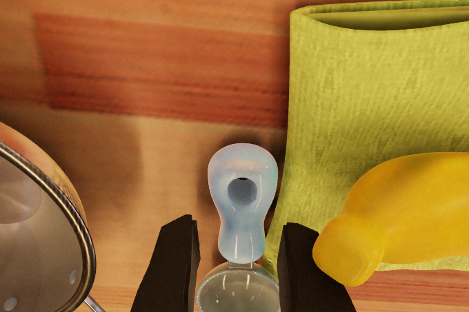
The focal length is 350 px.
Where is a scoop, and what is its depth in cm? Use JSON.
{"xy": [248, 203], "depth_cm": 11.0}
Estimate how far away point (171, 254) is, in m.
0.101
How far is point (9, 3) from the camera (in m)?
0.095
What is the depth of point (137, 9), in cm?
9.6
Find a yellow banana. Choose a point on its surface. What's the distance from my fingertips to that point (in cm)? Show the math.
Where the fingertips would meet: at (240, 241), depth ≈ 12.2 cm
Yellow banana: at (409, 209), depth ≈ 8.3 cm
Ahead = object depth - fingertip depth = 8.3 - 12.2 = -3.9 cm
Right of the fingertips ≈ 3.9 cm
Down from the fingertips ≈ -1.7 cm
Total distance = √(ahead² + right² + down²) = √((-3.9)² + 3.9² + (-1.7)²) = 5.8 cm
